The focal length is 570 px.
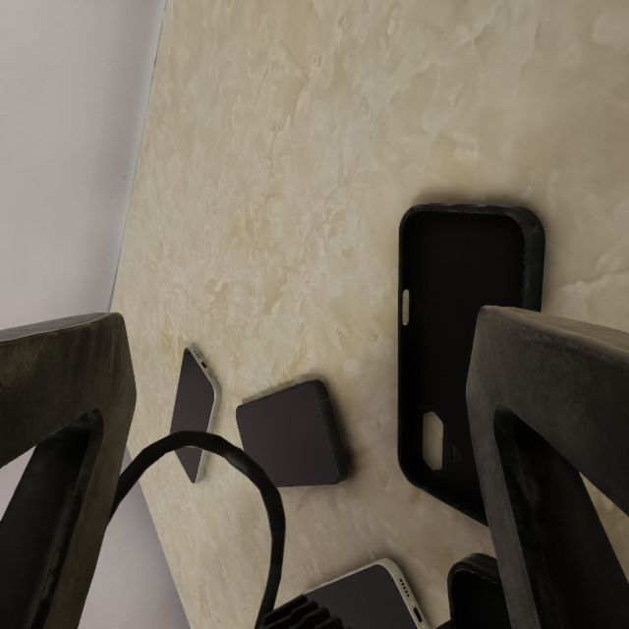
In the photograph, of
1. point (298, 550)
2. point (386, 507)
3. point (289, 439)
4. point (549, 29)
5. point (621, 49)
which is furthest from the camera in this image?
point (298, 550)

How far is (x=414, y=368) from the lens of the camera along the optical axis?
0.310 meters

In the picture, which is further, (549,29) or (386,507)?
(386,507)

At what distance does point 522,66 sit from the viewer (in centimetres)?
23.5

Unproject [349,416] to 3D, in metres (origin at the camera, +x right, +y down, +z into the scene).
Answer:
(0.023, 0.066, 0.375)

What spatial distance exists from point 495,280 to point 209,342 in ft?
1.108

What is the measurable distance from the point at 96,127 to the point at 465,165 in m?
0.484

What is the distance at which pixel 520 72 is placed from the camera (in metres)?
0.236

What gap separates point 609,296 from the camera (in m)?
0.221

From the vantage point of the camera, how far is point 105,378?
0.069 metres

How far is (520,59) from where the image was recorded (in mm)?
235

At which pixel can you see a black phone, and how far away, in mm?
(275,434), 441 mm

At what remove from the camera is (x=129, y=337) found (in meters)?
0.755

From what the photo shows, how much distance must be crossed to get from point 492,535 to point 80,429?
0.167 ft

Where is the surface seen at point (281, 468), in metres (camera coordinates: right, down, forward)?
(-0.025, 0.118, 0.441)

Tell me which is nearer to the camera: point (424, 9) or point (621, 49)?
point (621, 49)

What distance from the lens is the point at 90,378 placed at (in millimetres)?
65

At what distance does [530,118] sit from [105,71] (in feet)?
1.565
